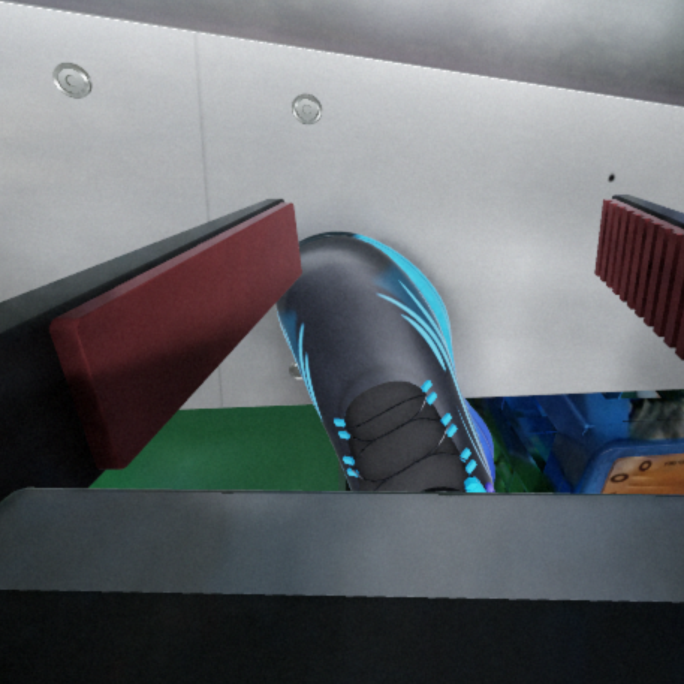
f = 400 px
Checking: how far is pixel (566, 38) from my camera right now?
[1] 18 centimetres
[2] 9 centimetres
[1] 18 centimetres
In this picture, how far from the camera is pixel (289, 217)?
[1] 11 centimetres
[2] 8 centimetres
[1] 11 centimetres
Check which of pixel (391, 62) and pixel (591, 300) is farther from the camera.
[1] pixel (591, 300)
[2] pixel (391, 62)
[1] pixel (591, 300)
Pixel (15, 304) is how far from the camera?
[1] 6 centimetres
[2] 8 centimetres
[3] 12 centimetres
[4] 4 centimetres
[1] 6 centimetres
